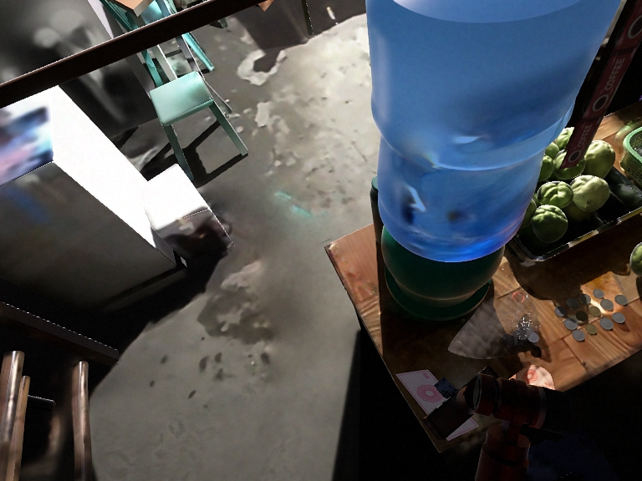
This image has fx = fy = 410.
(1) is the chayote @ column 559, row 194 further away than 200 centimetres from cam
Options: No | Yes
Solution: No
(2) Is the separation between the surface at column 596, row 13 and the camera under 20 centimetres?
Options: Yes | No
Solution: No
(3) Looking at this photo, is the stool @ column 180, row 107 or the clear plastic bag @ column 504, row 299 farther from where the picture was taken?
Options: the clear plastic bag | the stool
Solution: the stool
(4) Please tell me the depth of the surface at column 411, row 129 as seen from the camera.
Options: 28.5 centimetres | 144.0 centimetres | 48.9 centimetres | 83.9 centimetres
Solution: 48.9 centimetres
(5) Please tell me the depth of the surface at column 494, row 72 as seen from the camera.
Options: 38.4 centimetres | 167.9 centimetres | 102.7 centimetres | 62.8 centimetres
Solution: 38.4 centimetres
(6) Guess how far the surface at column 413, row 386 is from the lens.
Options: 320.0 centimetres | 171.0 centimetres | 91.4 centimetres | 598.7 centimetres
Solution: 91.4 centimetres
(7) Distance of the surface at column 394, row 98 from the lens?
Options: 12.3 centimetres | 47.4 centimetres | 24.2 centimetres
Solution: 47.4 centimetres
